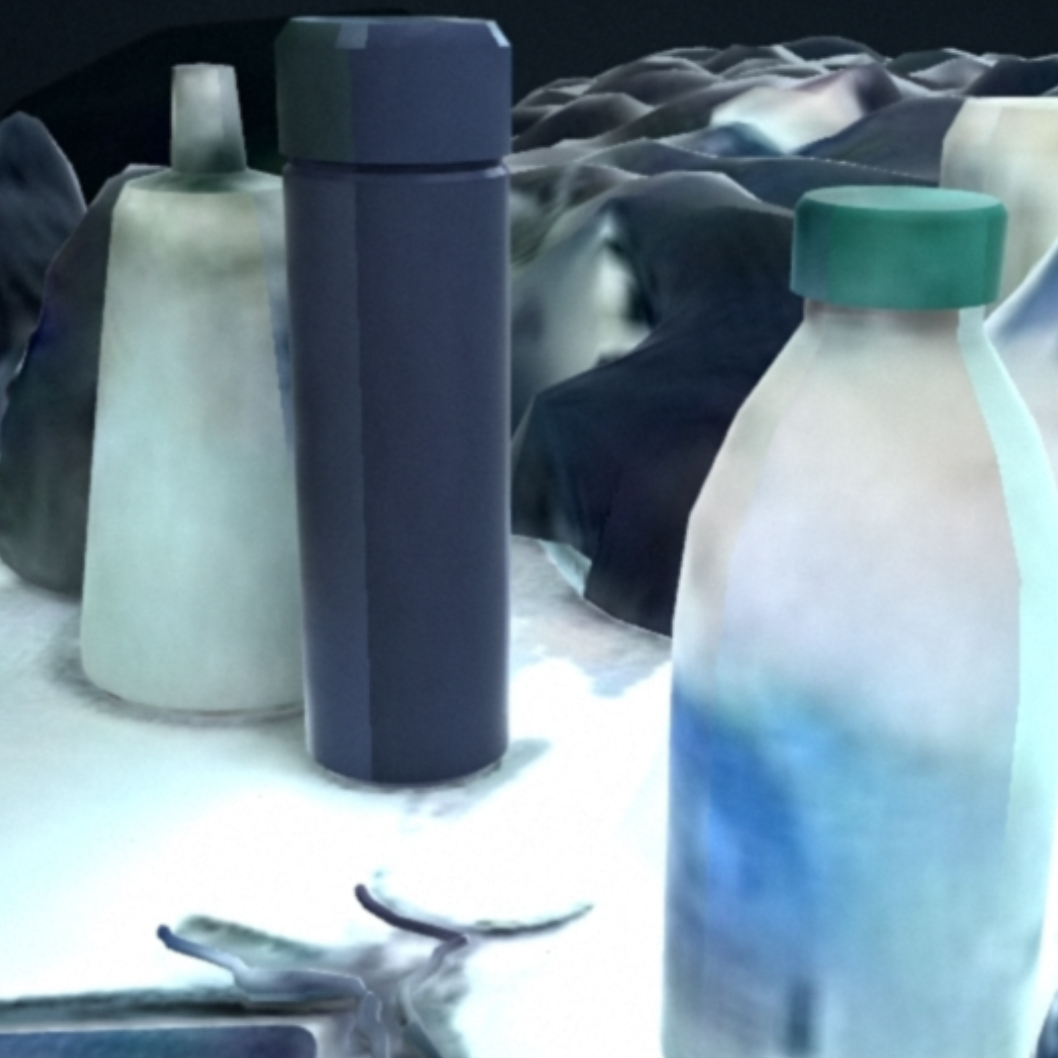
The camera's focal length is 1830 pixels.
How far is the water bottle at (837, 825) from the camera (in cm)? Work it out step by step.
Actual span ~ 6.6 cm
Edge pixels: (666, 820), (1053, 833)
Span in the image = sqrt((1053 - 666)**2 + (833 - 820)**2) = 387 px
Depth = focal length * actual span / span in the image = 1830 * 6.6 / 387 = 31.2 cm
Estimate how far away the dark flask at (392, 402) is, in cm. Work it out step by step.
Actual span ~ 22.2 cm
Edge pixels: (392, 16), (392, 787)
Span in the image = 787 - 16 = 771 px
Depth = focal length * actual span / span in the image = 1830 * 22.2 / 771 = 52.7 cm
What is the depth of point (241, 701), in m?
0.604
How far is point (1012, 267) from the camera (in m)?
0.744
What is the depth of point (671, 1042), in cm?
33.6
